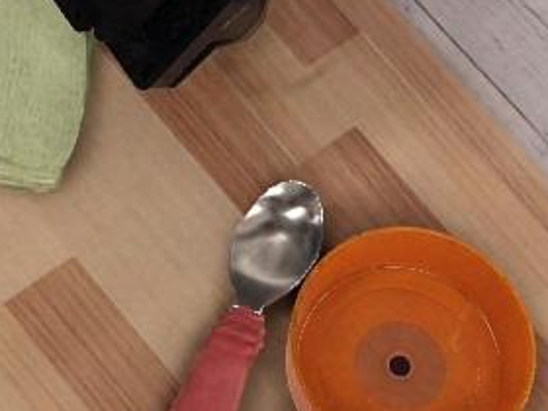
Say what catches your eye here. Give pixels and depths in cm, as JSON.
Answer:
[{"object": "orange pan", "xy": [425, 374], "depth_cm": 60.4}]

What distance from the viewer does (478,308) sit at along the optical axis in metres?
0.618

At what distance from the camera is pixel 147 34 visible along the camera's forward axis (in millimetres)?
565

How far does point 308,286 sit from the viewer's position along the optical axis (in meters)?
0.586

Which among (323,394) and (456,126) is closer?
(323,394)

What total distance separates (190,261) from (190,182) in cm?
3.2

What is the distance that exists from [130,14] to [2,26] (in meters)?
0.099

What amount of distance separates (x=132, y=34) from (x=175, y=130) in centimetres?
8.5

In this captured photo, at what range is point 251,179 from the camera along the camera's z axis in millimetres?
629

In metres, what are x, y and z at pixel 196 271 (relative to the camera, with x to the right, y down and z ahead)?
(-0.028, 0.024, 0.610)

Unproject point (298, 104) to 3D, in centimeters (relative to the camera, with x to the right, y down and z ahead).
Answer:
(1.0, -3.9, 64.6)

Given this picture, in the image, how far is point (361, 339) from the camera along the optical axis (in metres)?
0.605

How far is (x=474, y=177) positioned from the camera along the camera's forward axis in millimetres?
646

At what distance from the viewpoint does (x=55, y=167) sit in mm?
610

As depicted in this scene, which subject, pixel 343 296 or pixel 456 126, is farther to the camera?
pixel 456 126

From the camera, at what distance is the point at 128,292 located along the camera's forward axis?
60.2 cm

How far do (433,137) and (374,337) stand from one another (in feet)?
0.297
